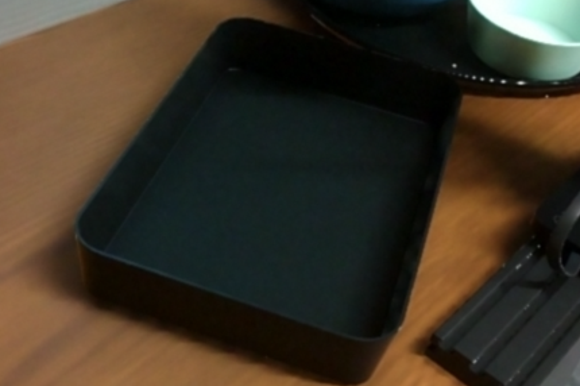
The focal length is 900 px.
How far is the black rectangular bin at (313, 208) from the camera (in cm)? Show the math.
Physical size ≈ 18.9 cm
Edges: (132, 140), (426, 238)
Apparent size = √((426 - 132)² + (238 - 140)²) = 310 px
Depth = focal length · physical size / apparent size = 900 · 18.9 / 310 = 54.9 cm
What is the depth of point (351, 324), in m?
0.516
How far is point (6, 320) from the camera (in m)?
0.491
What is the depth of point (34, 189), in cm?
57.3
